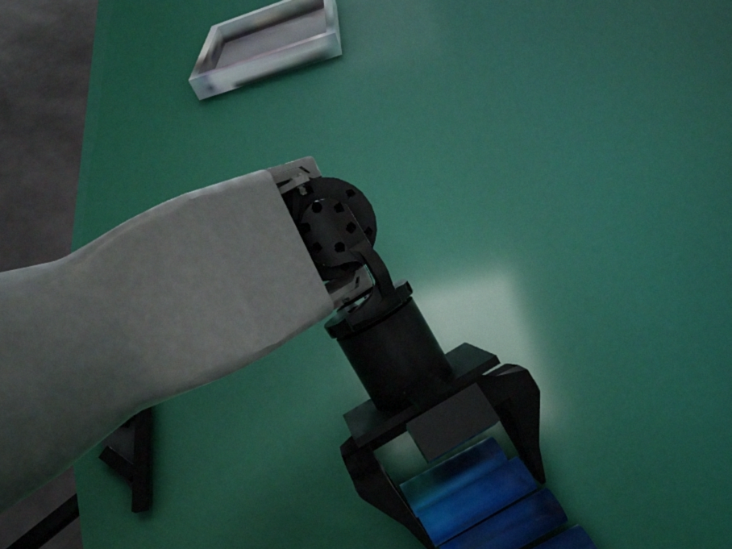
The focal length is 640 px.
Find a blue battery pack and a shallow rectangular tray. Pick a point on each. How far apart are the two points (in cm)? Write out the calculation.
Blue battery pack: pixel (483, 470), depth ≈ 44.0 cm
Shallow rectangular tray: pixel (274, 39), depth ≈ 78.6 cm
Difference across the image ≈ 47.2 cm
Depth difference = 78.6 − 44.0 = 34.6 cm
Distance = √(difference across the image² + depth difference²) = √(47.2² + 34.6²) = 58.5 cm
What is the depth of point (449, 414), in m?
0.328
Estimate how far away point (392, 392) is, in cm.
40.1
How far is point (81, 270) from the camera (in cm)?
28.9
